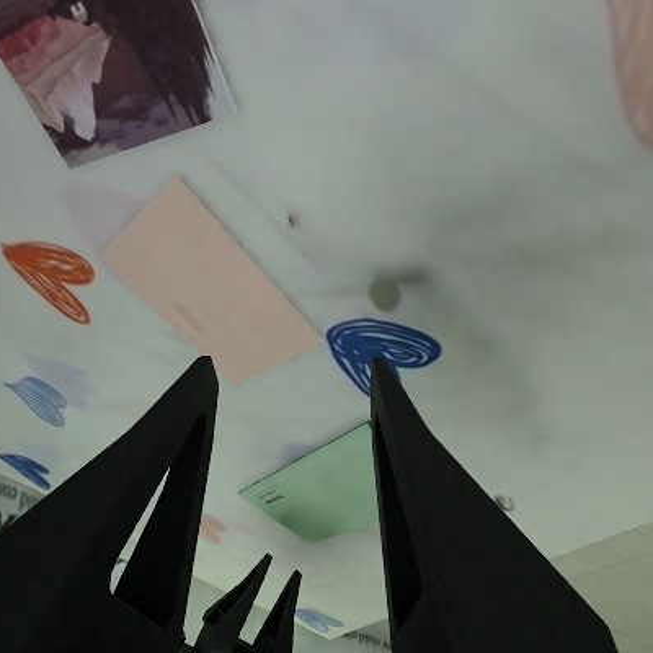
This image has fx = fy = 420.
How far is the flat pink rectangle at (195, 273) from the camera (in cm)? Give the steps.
True span ≈ 14.0 cm
Endpoints: (137, 215), (282, 360)
Span in pixels = sqrt((282 - 137)^2 + (360 - 215)^2) = 205 px
Depth = focal length * true span / span in pixels = 420 * 14.0 / 205 = 28.7 cm
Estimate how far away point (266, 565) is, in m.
0.38
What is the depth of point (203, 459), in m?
0.11
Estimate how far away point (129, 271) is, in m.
0.31
